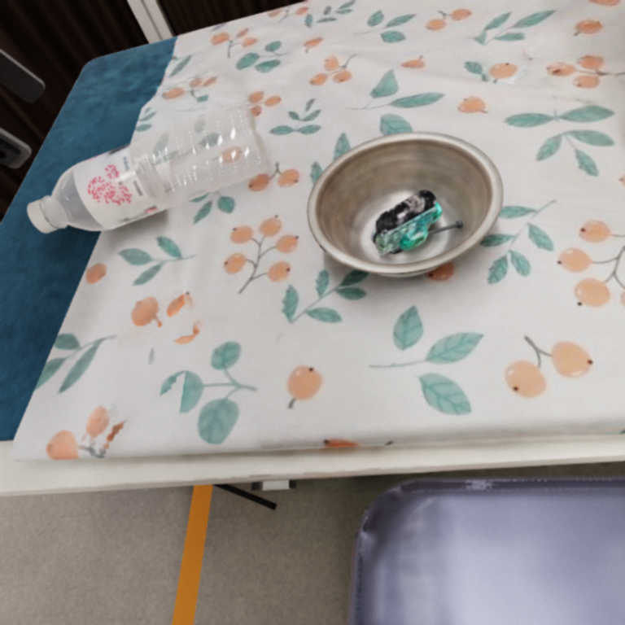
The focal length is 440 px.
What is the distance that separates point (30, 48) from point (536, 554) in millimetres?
1048

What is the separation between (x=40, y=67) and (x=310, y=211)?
27.64 inches

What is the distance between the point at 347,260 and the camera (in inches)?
11.35

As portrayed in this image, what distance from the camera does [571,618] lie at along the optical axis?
0.50 m

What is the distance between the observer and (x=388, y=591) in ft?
1.81

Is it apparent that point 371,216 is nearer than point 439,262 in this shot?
No

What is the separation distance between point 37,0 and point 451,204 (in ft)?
2.42

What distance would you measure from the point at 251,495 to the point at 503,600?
59.3 cm

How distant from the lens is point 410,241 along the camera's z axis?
1.038 feet

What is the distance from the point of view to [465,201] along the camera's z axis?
12.87 inches

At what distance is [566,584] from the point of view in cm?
51.4

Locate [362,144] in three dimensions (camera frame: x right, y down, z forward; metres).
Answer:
(0.040, -0.133, 0.345)

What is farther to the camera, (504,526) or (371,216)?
(504,526)

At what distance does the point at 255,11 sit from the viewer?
28.25 inches

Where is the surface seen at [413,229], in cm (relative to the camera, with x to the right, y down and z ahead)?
(7.4, -6.1, 31.6)

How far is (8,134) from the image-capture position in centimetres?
30.6

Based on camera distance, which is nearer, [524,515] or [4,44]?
[524,515]
